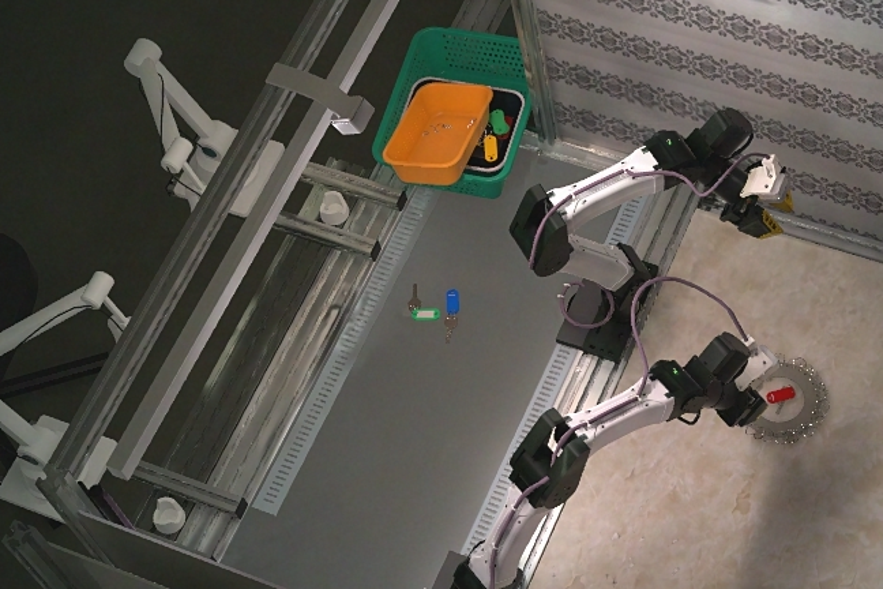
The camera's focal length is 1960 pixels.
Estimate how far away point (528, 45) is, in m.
3.39
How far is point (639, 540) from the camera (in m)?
3.22
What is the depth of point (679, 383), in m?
2.98
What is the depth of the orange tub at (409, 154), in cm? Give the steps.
Physical span ≈ 14.6 cm
Opposite edges: (404, 112), (474, 148)
Span in the image = √((474 − 404)² + (148 − 112)²) = 79 px
Depth = focal length × physical span ÷ span in the image = 1960 × 14.6 ÷ 79 = 362.2 cm
